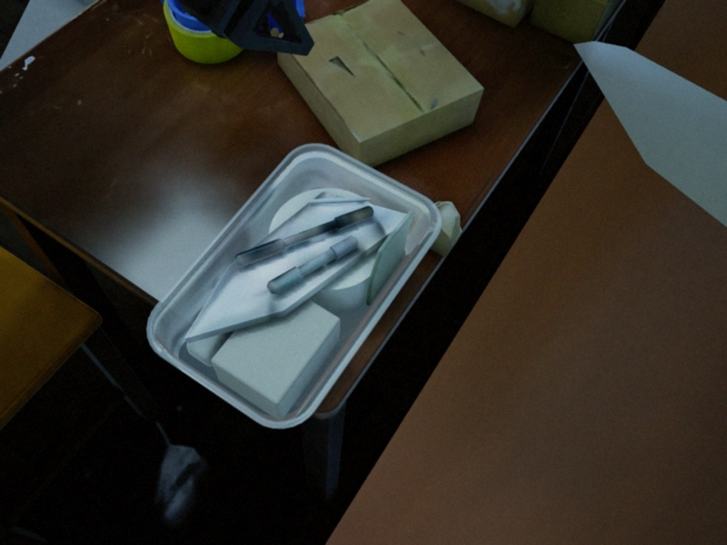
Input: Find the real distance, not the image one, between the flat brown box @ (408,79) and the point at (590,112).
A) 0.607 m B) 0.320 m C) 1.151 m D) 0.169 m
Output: C) 1.151 m
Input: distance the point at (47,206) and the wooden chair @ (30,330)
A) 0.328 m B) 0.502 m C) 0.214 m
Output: A) 0.328 m
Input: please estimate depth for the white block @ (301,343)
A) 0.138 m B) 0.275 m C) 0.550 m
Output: C) 0.550 m
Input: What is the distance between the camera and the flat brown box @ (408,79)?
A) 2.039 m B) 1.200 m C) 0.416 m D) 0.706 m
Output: D) 0.706 m
